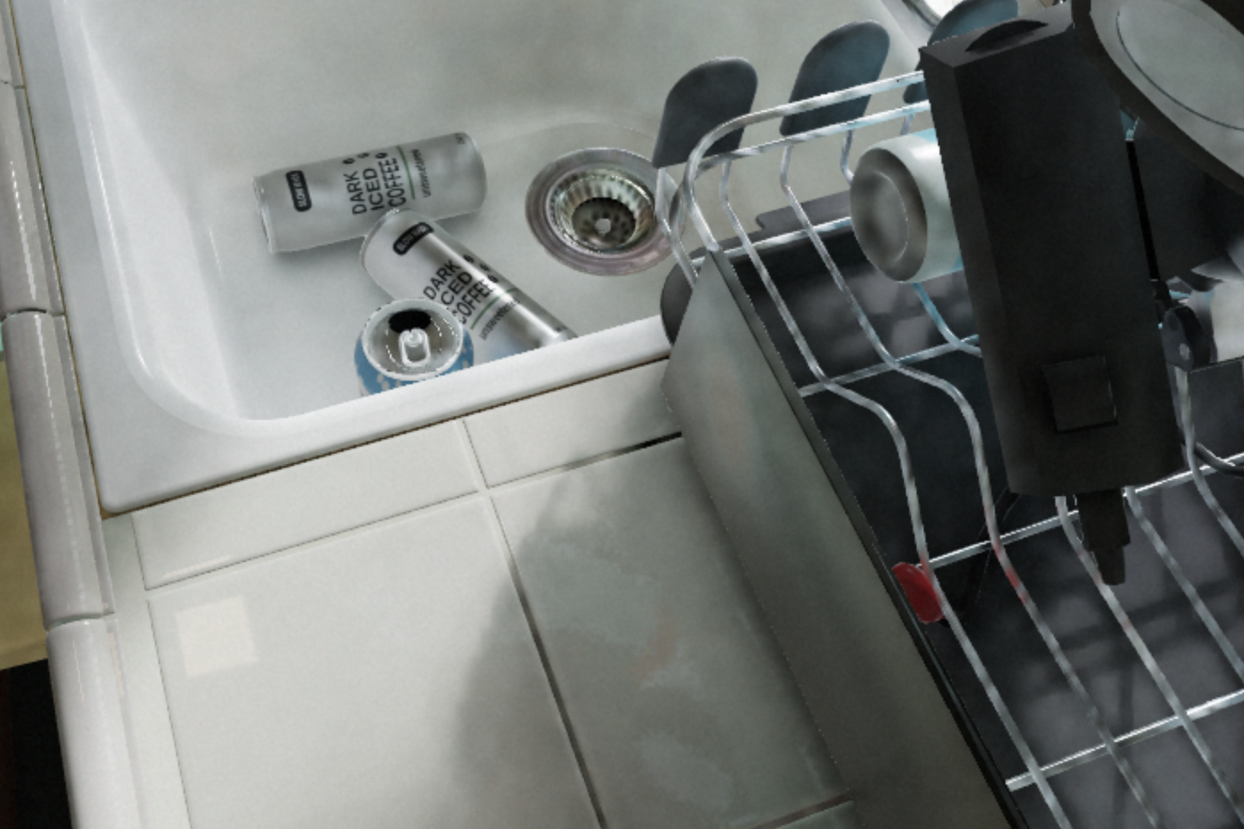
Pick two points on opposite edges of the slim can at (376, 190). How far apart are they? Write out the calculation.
True span ~ 15.4 cm
Edge pixels: (259, 215), (483, 168)
Span in the image = sqrt((483 - 259)**2 + (215 - 168)**2) = 229 px
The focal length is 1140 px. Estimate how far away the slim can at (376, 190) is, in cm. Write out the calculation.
Depth = focal length * true span / span in the image = 1140 * 15.4 / 229 = 76.7 cm
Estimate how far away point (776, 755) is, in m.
0.45
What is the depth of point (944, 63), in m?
0.30
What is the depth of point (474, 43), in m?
0.79
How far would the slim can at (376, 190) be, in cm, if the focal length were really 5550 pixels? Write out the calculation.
Depth = focal length * true span / span in the image = 5550 * 15.4 / 229 = 373.2 cm
